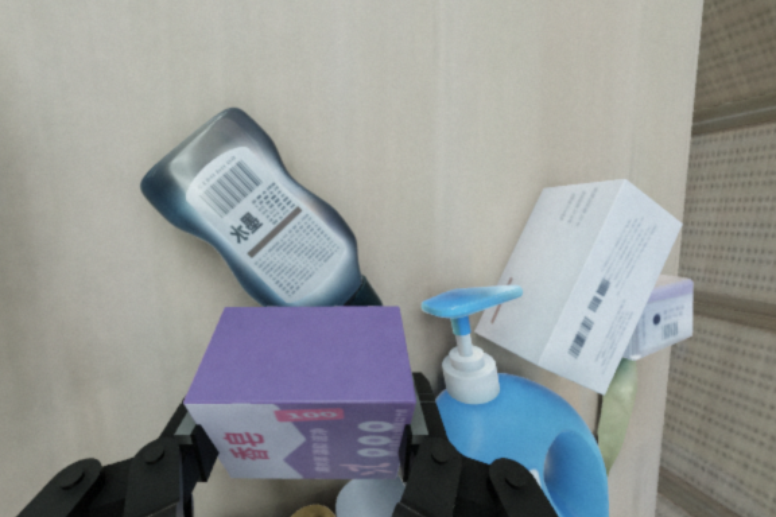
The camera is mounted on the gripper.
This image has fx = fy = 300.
Out of the dark grey bottle near [241, 221] and the white box near [565, 273], which one is the farther away? white box
I'm curious how wide the purple small package near [253, 400] is. I need it in m. Leave out the unit. 0.069
What's the distance to the purple small package near [253, 400] from the camera position, in m? Leave out the unit. 0.089
